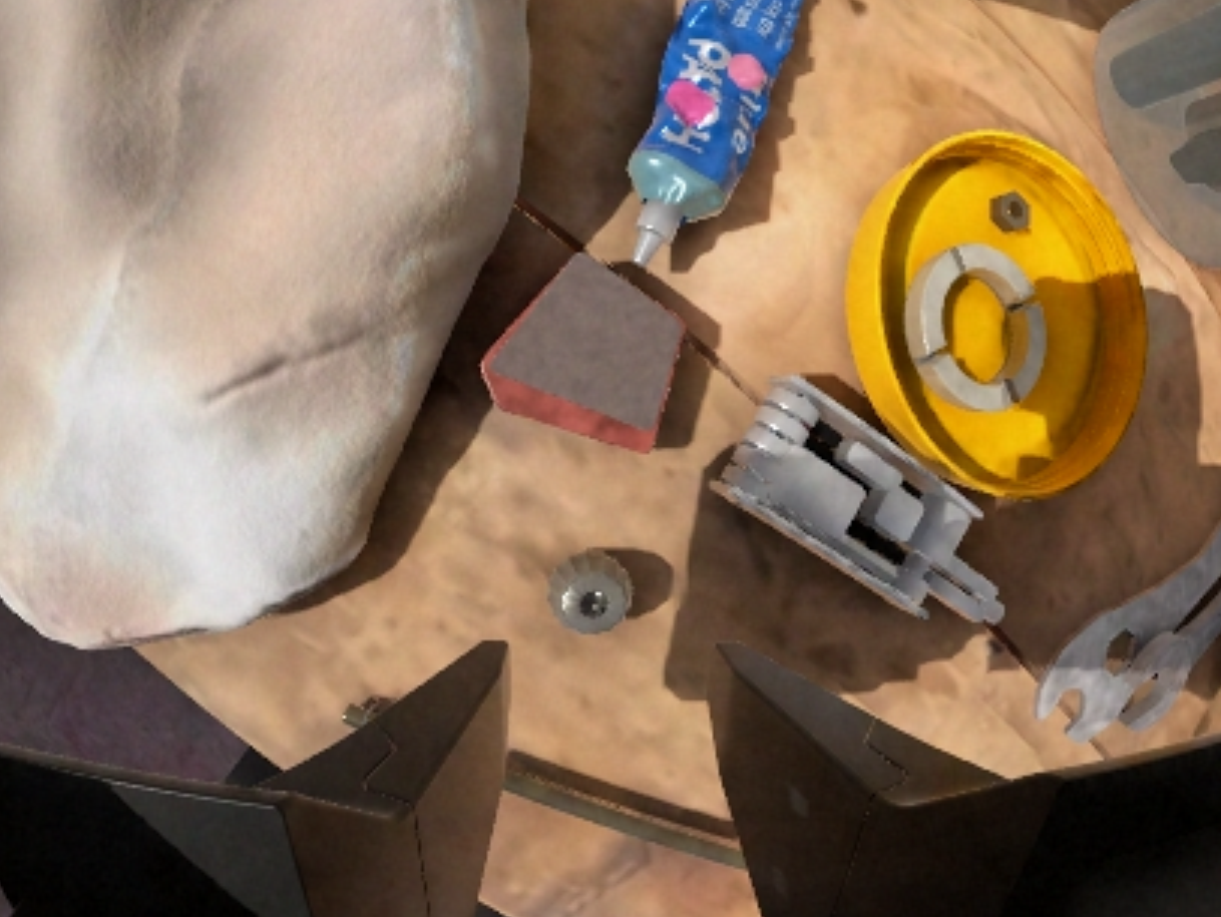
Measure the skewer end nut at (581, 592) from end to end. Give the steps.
Actual span ≈ 1.8 cm
Opposite edges: (547, 592), (630, 592)
Apparent span = 630 - 547 = 83 px
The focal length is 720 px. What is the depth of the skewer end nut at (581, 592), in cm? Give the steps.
Distance = focal length × actual span / apparent span = 720 × 1.8 / 83 = 15.6 cm
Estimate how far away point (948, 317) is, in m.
0.157
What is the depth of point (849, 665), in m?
0.170
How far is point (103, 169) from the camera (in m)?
0.108
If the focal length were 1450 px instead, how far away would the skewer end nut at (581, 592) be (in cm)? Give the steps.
Distance = focal length × actual span / apparent span = 1450 × 1.8 / 83 = 31.4 cm
